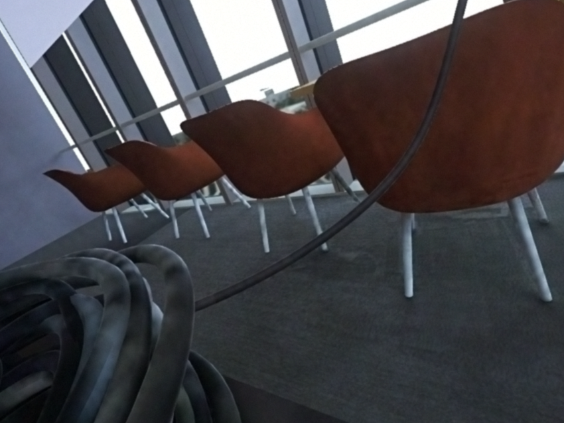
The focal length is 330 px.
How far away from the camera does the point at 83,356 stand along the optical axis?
0.078 m

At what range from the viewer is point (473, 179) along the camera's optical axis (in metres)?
0.781

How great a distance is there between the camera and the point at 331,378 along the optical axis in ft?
3.123

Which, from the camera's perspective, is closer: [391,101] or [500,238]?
[391,101]

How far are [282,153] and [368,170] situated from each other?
1.687ft

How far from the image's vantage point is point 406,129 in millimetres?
754

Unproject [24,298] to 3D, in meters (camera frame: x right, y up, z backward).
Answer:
(-0.095, -0.032, -0.125)

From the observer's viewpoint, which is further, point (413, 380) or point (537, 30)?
point (413, 380)

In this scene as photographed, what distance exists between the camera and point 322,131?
4.591 feet

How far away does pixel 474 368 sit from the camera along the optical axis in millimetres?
820

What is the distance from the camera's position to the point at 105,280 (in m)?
0.084

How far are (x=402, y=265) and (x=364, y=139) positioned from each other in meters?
0.644

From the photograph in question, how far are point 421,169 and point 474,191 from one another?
143 mm

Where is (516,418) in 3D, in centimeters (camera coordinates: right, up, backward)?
(50.1, -44.0, -69.5)

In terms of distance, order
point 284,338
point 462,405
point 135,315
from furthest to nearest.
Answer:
point 284,338
point 462,405
point 135,315

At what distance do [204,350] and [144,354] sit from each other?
1.323m

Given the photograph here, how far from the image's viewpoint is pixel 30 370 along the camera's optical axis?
0.107m
